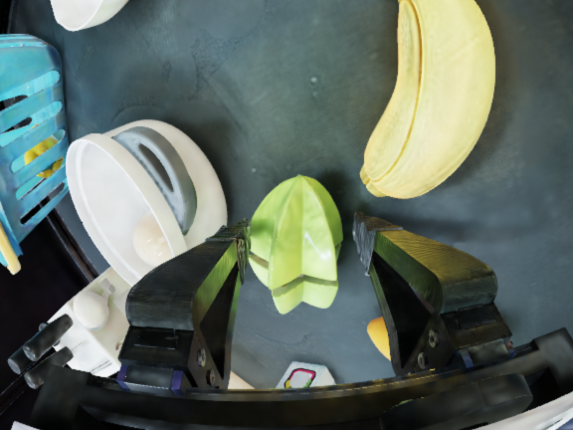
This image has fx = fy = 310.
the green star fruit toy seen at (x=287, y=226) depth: 0.128 m.
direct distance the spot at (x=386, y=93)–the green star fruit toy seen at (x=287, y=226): 0.069 m.
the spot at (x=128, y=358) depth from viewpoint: 0.065 m.
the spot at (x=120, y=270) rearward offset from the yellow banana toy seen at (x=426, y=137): 0.125 m.
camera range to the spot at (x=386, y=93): 0.115 m.
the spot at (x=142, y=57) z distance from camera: 0.166 m.
